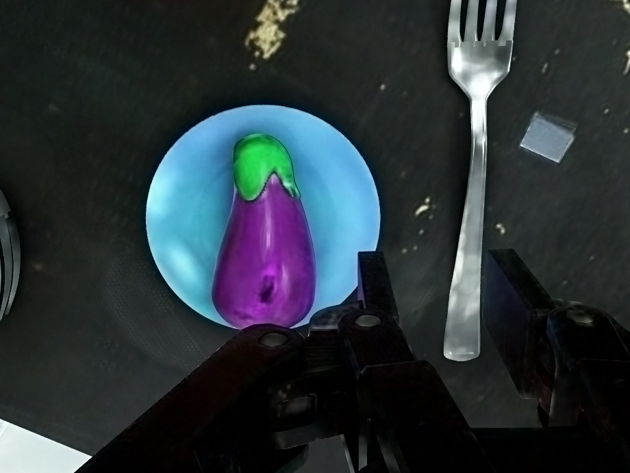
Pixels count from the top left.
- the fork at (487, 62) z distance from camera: 25.1 cm
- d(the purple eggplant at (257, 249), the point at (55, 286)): 11.1 cm
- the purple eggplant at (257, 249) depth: 23.5 cm
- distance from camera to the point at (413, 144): 26.5 cm
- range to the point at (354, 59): 25.3 cm
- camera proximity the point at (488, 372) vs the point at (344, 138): the point at (344, 138)
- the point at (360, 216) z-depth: 26.2 cm
